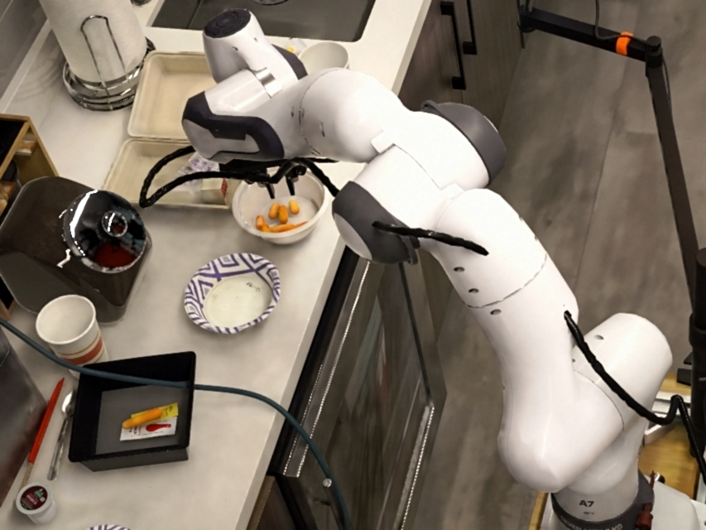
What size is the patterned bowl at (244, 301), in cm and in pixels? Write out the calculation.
Real size ≈ 14.6 cm
Opposite edges: (185, 293), (279, 293)
Size in the image = 279 - 185 = 94 px
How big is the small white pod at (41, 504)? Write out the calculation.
Real size ≈ 6.1 cm
Opposite edges: (21, 488), (55, 515)
Size in the image = √((55 - 21)² + (515 - 488)²) = 43 px
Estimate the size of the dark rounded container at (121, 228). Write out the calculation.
Real size ≈ 12.7 cm
Opposite edges: (73, 200), (135, 261)
Size in the image = √((135 - 73)² + (261 - 200)²) = 87 px
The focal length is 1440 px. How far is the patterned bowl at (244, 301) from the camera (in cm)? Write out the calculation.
Distance = focal length · real size / size in the image = 1440 · 14.6 / 94 = 223.7 cm
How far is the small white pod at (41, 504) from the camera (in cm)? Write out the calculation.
Distance = focal length · real size / size in the image = 1440 · 6.1 / 43 = 204.3 cm
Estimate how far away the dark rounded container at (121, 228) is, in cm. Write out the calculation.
Distance = focal length · real size / size in the image = 1440 · 12.7 / 87 = 210.2 cm
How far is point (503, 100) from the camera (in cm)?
339.4
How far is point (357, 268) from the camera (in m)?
2.29
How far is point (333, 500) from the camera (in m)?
2.11
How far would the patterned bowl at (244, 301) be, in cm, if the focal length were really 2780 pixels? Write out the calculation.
Distance = focal length · real size / size in the image = 2780 · 14.6 / 94 = 431.8 cm
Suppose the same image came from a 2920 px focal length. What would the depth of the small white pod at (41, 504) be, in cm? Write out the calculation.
Distance = focal length · real size / size in the image = 2920 · 6.1 / 43 = 414.2 cm
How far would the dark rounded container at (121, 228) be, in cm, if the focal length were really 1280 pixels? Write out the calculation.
Distance = focal length · real size / size in the image = 1280 · 12.7 / 87 = 186.9 cm
